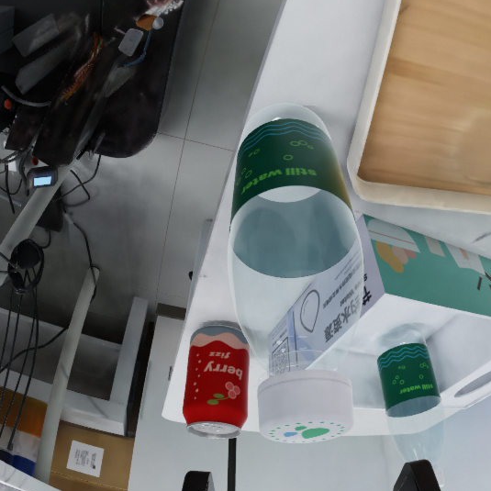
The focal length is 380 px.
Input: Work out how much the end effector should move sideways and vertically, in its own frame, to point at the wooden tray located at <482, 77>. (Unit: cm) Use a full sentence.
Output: To line the gripper up with the wooden tray located at <482, 77> in its own frame, it should move 13 centimetres right and 13 centimetres up.
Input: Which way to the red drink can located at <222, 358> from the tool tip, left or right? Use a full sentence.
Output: The lateral correction needed for the red drink can located at <222, 358> is to the left.
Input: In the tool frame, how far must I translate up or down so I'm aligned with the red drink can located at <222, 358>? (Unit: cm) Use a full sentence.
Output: For the arm to point straight at the red drink can located at <222, 358>, its up/down shift in the gripper frame is 14 centimetres down.
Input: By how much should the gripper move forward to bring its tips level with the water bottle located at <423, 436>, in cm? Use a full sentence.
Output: Measured along the approach axis, the fingertips are short of the water bottle located at <423, 436> by 14 centimetres.
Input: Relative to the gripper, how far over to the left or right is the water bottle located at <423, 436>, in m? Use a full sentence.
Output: Centering the tool tip on the water bottle located at <423, 436> calls for a sideways translation of 0.14 metres right.
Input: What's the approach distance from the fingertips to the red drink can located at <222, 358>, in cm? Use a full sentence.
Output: Only counting the approach direction, the red drink can located at <222, 358> is forward of the fingertip plane by 22 centimetres.
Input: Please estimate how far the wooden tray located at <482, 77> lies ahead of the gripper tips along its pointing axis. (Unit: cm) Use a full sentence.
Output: In the gripper's forward direction, the gap from the tips to the wooden tray located at <482, 77> measures 16 centimetres.
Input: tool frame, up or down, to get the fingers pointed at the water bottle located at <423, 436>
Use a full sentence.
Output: In gripper coordinates, pointing straight at the water bottle located at <423, 436> requires the gripper to move down.
